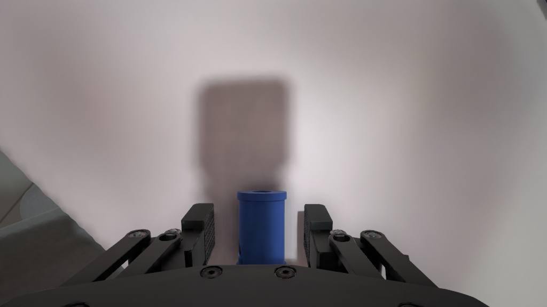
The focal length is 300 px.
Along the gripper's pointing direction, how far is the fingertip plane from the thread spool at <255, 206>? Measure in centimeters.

Approx. 0.7 cm.

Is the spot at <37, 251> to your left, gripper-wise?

yes

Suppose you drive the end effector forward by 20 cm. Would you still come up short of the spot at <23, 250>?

yes

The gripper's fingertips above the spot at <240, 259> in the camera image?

Yes.

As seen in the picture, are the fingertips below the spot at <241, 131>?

Yes.

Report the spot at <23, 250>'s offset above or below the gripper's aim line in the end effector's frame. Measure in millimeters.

Go 139 mm down.

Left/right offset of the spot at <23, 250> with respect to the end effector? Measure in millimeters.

Estimate: 312 mm left.

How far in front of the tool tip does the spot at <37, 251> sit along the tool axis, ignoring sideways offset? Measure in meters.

About 0.253 m, forward only.

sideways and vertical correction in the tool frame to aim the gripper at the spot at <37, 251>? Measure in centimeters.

Move the gripper 29.9 cm left and 14.3 cm down.

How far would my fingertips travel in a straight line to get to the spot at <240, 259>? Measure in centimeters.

2.0 cm in a straight line.

